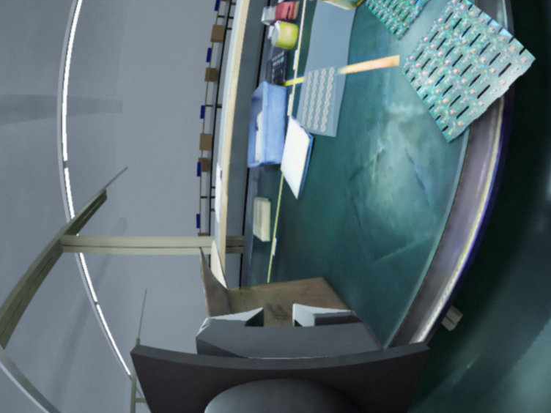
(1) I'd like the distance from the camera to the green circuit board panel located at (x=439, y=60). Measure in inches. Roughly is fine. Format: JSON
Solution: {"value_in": 8}
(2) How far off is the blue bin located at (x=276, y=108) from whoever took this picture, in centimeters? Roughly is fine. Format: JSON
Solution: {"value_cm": 67}
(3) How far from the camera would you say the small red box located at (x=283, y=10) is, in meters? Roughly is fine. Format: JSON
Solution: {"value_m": 0.60}
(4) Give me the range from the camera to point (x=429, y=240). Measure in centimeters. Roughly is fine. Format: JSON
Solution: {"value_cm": 25}
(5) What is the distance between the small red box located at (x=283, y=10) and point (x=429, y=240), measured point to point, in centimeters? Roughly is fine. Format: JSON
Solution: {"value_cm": 75}
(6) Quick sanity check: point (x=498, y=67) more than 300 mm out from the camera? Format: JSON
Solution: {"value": false}
